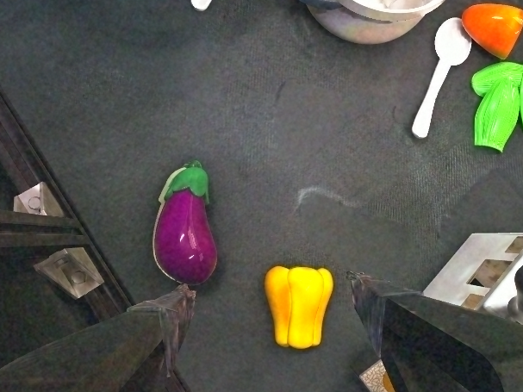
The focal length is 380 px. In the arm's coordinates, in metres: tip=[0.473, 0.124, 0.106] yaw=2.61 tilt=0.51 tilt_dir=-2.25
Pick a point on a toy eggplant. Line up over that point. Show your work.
Toy eggplant: pixel (189, 238)
Going straight down, the gripper lands at: (252, 264)
Gap right in the picture ≈ -0.040 m
Gap up in the picture ≈ 0.021 m
Picture right, in the arm's axes = (cos(yaw), sin(yaw)) = (cos(2.61), sin(2.61)) = (-0.862, 0.507)
Picture up, in the arm's axes = (-sin(yaw), cos(yaw)) = (-0.507, -0.862)
Move = gap right × picture right + gap up × picture up = -0.040 × (-0.862, 0.507) + 0.021 × (-0.507, -0.862) = (0.024, -0.038) m
Target = tip + move = (0.473, 0.124) + (0.024, -0.038) = (0.497, 0.086) m
Length of the move = √(0.024² + (-0.038)²) = 0.045 m
Already lined up (within 0.02 m)? 0.045 ≥ 0.02, so no
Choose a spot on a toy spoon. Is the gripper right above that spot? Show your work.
Toy spoon: pixel (455, 33)
Going straight down, the gripper lands at: (252, 264)
Gap right in the picture ≈ 0.172 m
Gap up in the picture ≈ 0.180 m
Picture right, in the arm's axes = (cos(yaw), sin(yaw)) = (cos(2.61), sin(2.61)) = (-0.862, 0.507)
Picture up, in the arm's axes = (-sin(yaw), cos(yaw)) = (-0.507, -0.862)
Move = gap right × picture right + gap up × picture up = 0.172 × (-0.862, 0.507) + 0.180 × (-0.507, -0.862) = (-0.240, -0.068) m
Target = tip + move = (0.473, 0.124) + (-0.240, -0.068) = (0.233, 0.056) m
Length of the move = √((-0.240)² + (-0.068)²) = 0.249 m
Lined up (within 0.02 m)? 0.249 ≥ 0.02, so no
